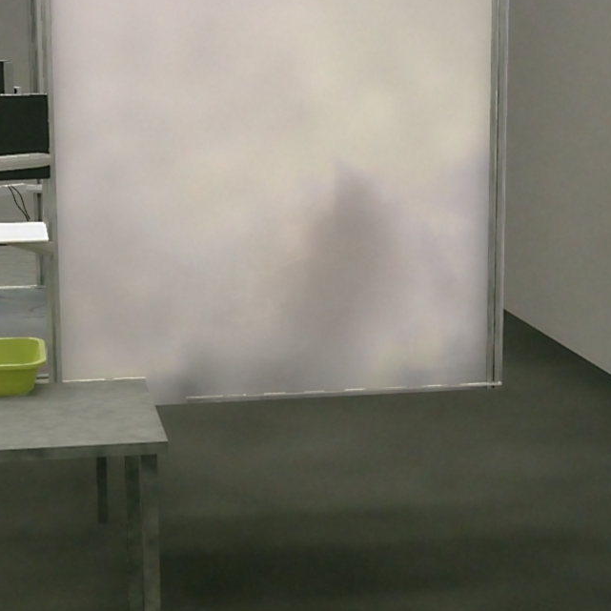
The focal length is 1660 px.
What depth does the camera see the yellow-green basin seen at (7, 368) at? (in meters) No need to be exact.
3.5
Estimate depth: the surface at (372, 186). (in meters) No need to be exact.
3.8
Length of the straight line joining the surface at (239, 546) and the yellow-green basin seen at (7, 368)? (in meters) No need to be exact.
1.6
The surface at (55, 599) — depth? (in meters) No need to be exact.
4.5
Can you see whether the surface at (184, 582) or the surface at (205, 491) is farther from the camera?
surface at (205, 491)
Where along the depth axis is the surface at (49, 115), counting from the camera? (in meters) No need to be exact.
3.6
